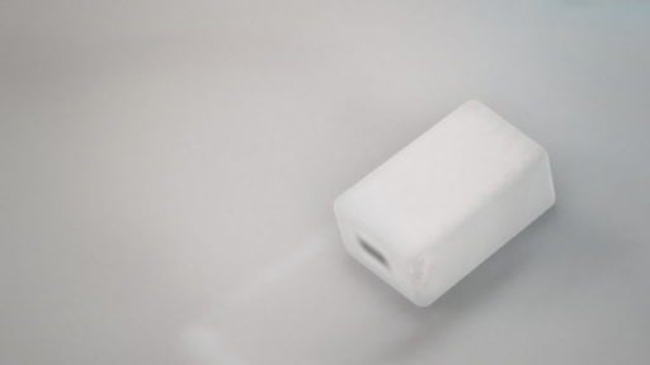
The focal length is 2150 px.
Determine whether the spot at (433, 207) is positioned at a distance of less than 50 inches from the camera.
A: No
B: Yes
B
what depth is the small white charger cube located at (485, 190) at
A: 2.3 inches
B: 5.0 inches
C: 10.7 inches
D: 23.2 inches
D
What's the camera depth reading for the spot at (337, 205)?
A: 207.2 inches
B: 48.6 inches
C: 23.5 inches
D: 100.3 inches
C
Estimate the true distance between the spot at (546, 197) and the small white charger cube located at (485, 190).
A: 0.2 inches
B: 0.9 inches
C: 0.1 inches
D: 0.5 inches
B
